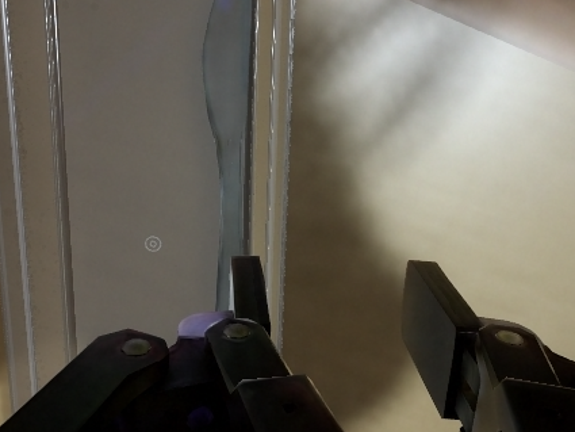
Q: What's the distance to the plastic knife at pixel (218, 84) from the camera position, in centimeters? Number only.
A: 21.6
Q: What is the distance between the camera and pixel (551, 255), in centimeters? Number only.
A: 25.8
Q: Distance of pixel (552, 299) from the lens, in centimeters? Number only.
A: 26.4
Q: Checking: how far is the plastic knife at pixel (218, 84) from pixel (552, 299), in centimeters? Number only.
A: 15.5
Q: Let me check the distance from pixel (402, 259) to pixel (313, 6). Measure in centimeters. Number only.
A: 9.9
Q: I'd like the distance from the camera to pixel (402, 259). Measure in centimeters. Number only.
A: 25.2
